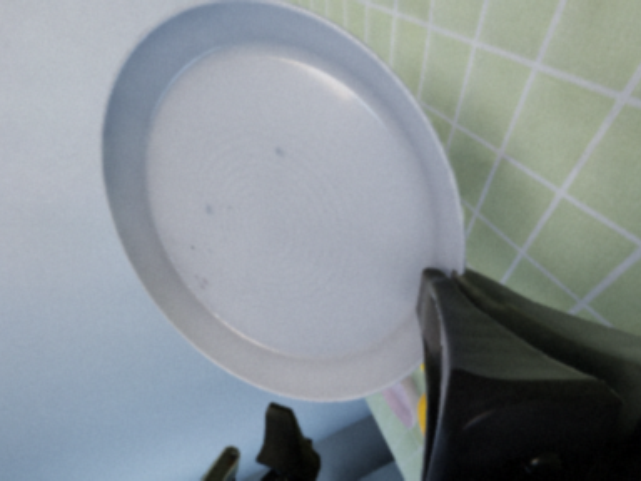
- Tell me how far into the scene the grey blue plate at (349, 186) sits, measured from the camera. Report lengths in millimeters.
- Roughly 131 millimeters from the viewpoint.
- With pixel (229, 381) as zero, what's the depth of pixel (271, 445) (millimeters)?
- Something like -1129 millimeters.
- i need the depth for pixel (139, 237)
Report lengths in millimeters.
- It's about 186 millimeters away.
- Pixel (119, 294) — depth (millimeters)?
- Close to 724 millimeters.
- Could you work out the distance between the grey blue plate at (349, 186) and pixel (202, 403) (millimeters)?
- My estimate is 1640 millimeters.
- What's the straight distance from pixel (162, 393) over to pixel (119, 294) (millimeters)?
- roughly 683 millimeters
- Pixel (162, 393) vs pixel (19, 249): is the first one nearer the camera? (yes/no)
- no
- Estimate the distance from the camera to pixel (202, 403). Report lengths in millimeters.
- Looks like 1446 millimeters.
